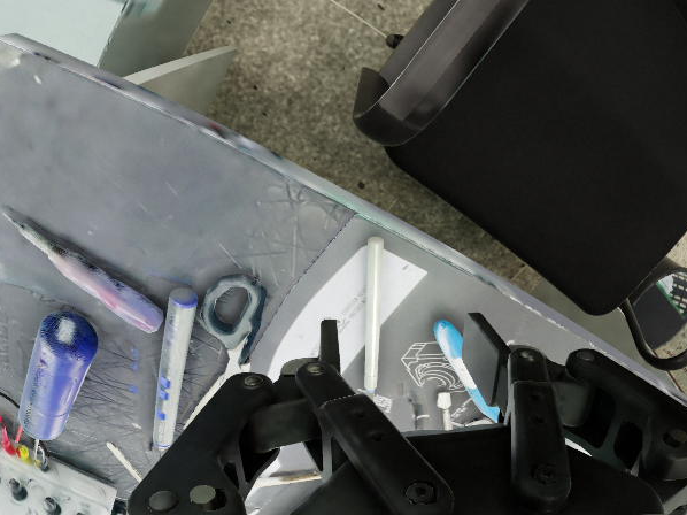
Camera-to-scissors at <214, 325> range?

236 mm

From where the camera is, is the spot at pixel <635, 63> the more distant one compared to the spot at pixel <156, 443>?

yes

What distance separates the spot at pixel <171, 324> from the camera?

225 mm

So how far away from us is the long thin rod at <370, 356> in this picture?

250 mm

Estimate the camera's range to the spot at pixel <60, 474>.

324 mm

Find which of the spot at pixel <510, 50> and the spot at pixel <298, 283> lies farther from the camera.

the spot at pixel <510, 50>

